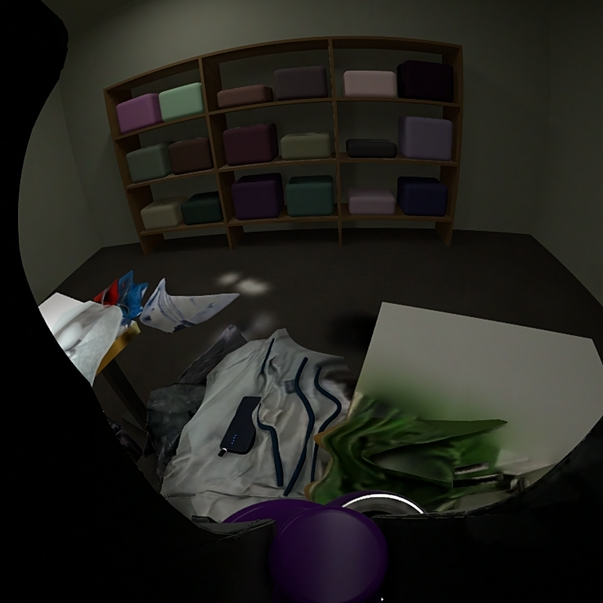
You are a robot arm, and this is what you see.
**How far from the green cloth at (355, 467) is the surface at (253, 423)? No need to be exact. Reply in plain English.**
The real-world distance between the surface at (253, 423) and the green cloth at (355, 467) is approximately 25 cm.

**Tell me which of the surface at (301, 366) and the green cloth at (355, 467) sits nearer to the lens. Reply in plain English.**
For the surface at (301, 366) versus the green cloth at (355, 467), closer to the camera is the green cloth at (355, 467).

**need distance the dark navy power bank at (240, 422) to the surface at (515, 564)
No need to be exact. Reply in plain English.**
The segment joining the dark navy power bank at (240, 422) and the surface at (515, 564) has a length of 63 cm.

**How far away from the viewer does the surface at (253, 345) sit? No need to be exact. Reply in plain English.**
The distance from the camera to the surface at (253, 345) is 90 cm.

